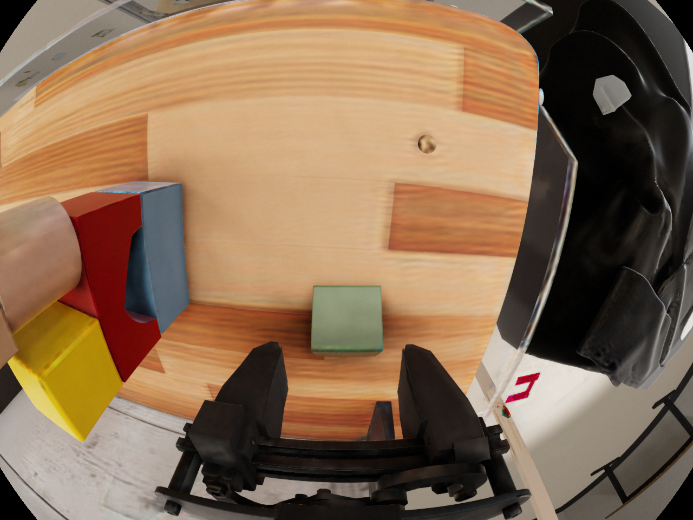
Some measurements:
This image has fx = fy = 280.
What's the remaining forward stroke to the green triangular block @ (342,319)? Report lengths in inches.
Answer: 0.5 inches
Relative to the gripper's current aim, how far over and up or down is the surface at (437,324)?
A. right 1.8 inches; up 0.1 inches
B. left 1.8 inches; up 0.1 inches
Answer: A
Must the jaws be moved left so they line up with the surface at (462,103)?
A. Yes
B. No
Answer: B
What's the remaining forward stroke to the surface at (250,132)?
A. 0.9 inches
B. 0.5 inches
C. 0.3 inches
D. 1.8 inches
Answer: A
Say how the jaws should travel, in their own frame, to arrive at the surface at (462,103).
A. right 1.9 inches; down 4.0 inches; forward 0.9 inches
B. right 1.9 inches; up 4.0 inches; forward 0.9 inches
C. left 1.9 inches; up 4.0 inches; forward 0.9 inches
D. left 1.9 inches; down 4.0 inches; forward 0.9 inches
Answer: B
